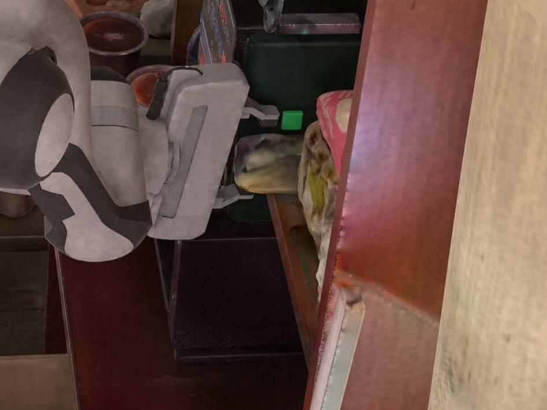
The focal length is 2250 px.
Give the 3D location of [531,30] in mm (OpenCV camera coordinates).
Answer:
(170, -115, 1484)

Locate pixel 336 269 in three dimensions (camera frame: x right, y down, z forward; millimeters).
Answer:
(55, 56, 1969)

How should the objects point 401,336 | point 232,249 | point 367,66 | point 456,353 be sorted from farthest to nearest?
point 232,249
point 401,336
point 367,66
point 456,353

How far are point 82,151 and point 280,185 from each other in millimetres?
362

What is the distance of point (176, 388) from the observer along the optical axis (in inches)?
96.47

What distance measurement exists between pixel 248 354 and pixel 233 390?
0.163 ft

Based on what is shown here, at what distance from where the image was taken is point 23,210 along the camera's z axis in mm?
3125

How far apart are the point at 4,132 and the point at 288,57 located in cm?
61.5

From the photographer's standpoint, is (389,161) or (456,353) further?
(389,161)

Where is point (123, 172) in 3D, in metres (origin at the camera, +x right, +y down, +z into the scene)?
(-0.138, -0.030, 2.071)

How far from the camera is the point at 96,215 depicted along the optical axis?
2.020 metres

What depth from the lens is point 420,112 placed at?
1868mm

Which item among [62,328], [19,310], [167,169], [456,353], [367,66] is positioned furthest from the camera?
[19,310]

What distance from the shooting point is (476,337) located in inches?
65.99

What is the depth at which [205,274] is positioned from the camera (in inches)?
94.90

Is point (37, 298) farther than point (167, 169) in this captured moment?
Yes

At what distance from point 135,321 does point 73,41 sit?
0.733 metres

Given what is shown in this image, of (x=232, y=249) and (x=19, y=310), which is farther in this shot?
(x=19, y=310)

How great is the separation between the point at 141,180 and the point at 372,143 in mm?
294

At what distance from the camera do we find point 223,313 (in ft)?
8.042

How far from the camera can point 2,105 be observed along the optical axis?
167.4 centimetres

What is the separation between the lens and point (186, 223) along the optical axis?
7.517 ft

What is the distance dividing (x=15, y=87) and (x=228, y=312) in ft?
2.661
